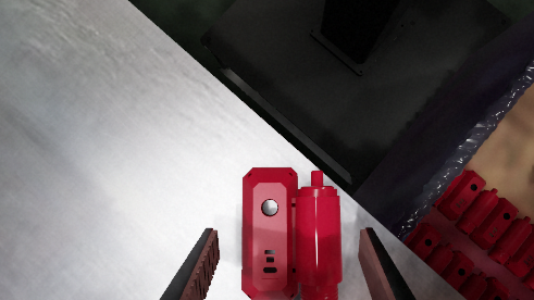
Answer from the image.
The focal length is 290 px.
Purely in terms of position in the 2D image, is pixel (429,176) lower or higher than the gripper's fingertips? higher
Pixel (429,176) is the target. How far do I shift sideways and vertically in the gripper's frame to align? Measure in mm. right 166; down 34
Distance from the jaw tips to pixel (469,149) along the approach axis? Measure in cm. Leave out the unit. 13.1
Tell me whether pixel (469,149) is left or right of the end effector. right
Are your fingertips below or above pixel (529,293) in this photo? above
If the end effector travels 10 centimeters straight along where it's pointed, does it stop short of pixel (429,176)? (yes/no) yes
